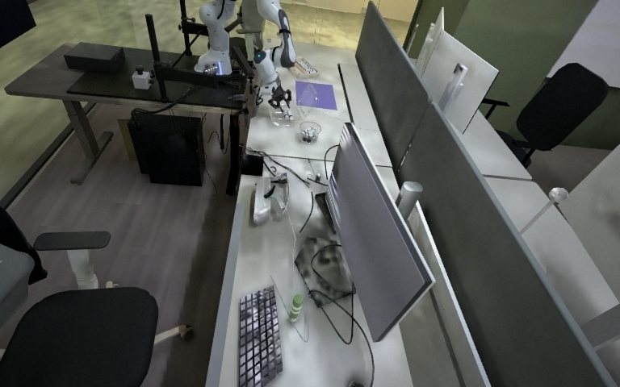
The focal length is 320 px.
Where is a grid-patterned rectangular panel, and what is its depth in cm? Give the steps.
Position in the image: (261, 336)
Endpoints: (239, 336), (279, 336)
Span in the image = 279 - 239 = 40 px
Real span: about 11.5 cm
Distance = focal length * real span / span in the image = 320 * 11.5 / 40 = 92.0 cm
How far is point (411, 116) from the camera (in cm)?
159.2
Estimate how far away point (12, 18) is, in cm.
183.4
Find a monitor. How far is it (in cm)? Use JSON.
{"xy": [375, 264], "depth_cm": 87.6}
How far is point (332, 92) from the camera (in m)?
2.18
